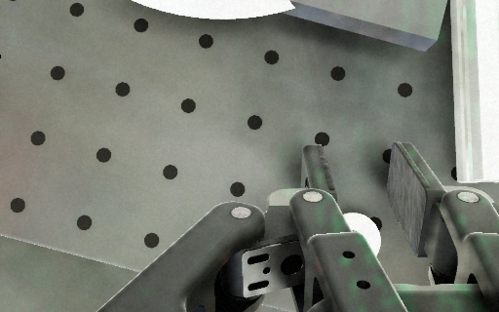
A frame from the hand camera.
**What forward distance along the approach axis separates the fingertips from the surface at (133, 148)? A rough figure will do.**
about 1 centimetre

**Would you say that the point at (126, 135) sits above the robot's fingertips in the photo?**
yes

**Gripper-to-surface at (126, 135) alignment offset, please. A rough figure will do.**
left 8 centimetres; up 1 centimetre

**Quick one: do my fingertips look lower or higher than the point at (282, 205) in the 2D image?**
higher

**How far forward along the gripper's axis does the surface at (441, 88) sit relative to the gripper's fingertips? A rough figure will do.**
about 2 centimetres

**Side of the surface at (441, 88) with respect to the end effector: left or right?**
right

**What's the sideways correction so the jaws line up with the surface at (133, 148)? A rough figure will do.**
left 8 centimetres

